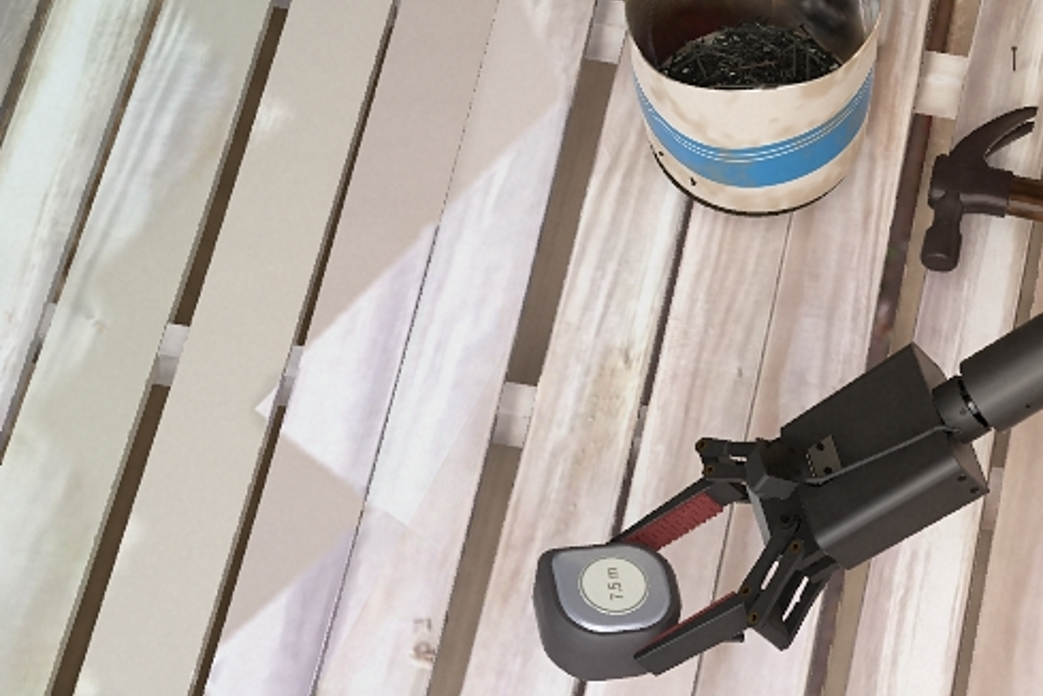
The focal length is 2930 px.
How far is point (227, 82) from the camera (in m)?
2.097
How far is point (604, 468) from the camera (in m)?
1.958
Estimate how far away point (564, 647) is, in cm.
166.8
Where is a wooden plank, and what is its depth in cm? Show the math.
Pixel: (399, 586)
Edges: (395, 396), (496, 422)
Size in the image = sqrt((496 - 395)^2 + (422 - 396)^2) = 104 px
Real size: about 7.2 cm
Depth = focal length * real size / size in the image = 2930 * 7.2 / 104 = 202.8 cm
